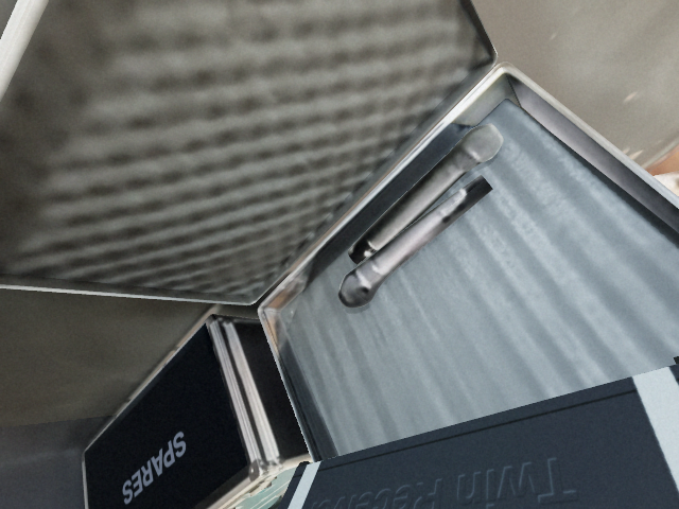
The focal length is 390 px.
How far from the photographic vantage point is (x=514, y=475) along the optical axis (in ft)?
0.93

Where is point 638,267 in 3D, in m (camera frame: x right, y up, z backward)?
(0.313, -0.014, -0.403)

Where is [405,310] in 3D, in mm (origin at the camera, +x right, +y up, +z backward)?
(95, -80, -555)

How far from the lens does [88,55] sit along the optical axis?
0.30m

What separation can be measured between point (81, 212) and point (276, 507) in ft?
2.09

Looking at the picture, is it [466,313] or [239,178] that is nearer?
[239,178]

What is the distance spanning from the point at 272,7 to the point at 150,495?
744 millimetres

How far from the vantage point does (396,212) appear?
55.4 cm

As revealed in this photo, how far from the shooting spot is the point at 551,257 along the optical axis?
0.46 meters

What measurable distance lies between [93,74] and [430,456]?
0.43 metres

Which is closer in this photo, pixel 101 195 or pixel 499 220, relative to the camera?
pixel 101 195

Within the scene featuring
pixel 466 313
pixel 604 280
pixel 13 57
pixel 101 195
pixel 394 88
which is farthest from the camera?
pixel 466 313

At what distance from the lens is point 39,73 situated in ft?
0.96

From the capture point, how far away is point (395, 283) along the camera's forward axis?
57.4cm

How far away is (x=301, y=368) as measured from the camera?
644mm

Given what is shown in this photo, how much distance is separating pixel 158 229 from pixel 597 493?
0.47 meters

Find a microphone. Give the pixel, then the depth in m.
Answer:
(370, 273), 0.560 m

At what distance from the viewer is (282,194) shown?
1.697 ft
